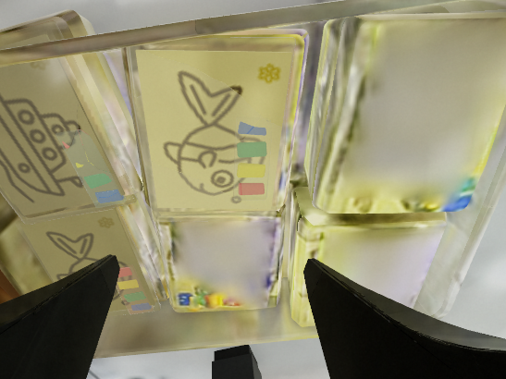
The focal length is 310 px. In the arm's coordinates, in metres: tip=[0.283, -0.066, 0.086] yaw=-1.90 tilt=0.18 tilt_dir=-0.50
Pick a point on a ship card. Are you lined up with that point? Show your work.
Ship card: pixel (24, 126)
Where the gripper would land: (211, 167)
Error right in the image ≈ -0.118 m
Error up in the image ≈ 0.025 m
Image right, in the arm's axes = (cos(yaw), sin(yaw)) = (cos(-1.90), sin(-1.90)) = (-0.323, -0.946)
Image up, in the arm's axes = (-sin(yaw), cos(yaw)) = (0.946, -0.323)
Move = error right × image right + error up × image up = -0.118 × (-0.323, -0.946) + 0.025 × (0.946, -0.323) = (0.062, 0.104) m
Target = tip + move = (0.283, -0.066) + (0.062, 0.104) = (0.345, 0.038) m
Distance to move = √(0.062² + 0.104²) = 0.121 m
Lined up (within 0.02 m)? 0.121 ≥ 0.02, so no
